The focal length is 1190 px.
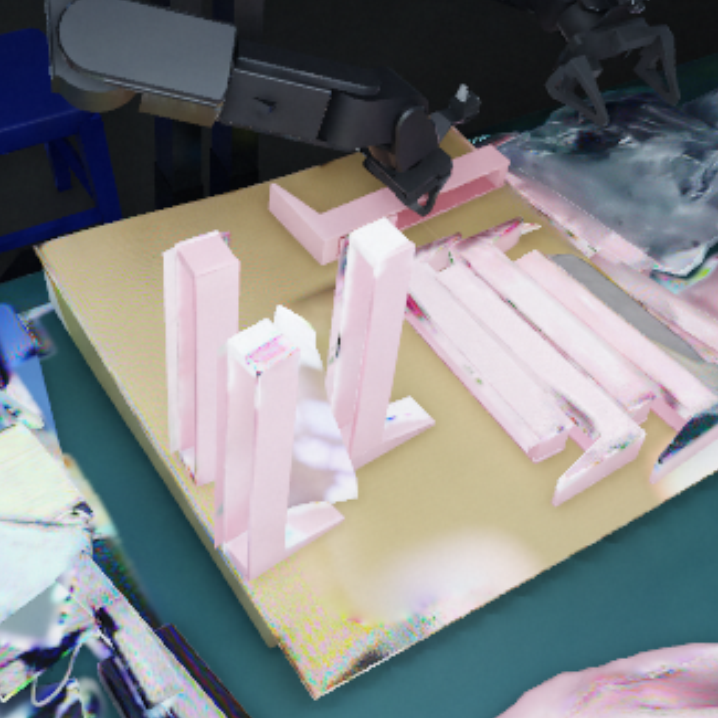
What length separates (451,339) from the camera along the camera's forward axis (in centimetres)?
121.6

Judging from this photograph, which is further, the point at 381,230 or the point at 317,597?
the point at 317,597

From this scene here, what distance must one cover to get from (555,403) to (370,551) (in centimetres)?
24.2

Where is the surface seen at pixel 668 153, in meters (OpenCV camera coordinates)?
(0.418, -0.278, 1.596)

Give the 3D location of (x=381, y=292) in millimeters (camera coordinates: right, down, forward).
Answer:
(18, -54, 967)

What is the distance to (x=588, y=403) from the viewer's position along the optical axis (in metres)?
1.175

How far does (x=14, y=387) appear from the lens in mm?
1276

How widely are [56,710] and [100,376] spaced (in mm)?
369

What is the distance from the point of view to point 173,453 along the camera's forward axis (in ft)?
3.689

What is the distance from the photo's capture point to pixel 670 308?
1394 mm

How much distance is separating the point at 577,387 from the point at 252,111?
422 millimetres

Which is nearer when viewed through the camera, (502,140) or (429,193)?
(429,193)

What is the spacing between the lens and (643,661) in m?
1.099

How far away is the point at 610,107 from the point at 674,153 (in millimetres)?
134

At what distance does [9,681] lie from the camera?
1.029 metres

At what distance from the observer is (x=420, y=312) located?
1242 millimetres

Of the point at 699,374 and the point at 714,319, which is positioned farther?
the point at 714,319
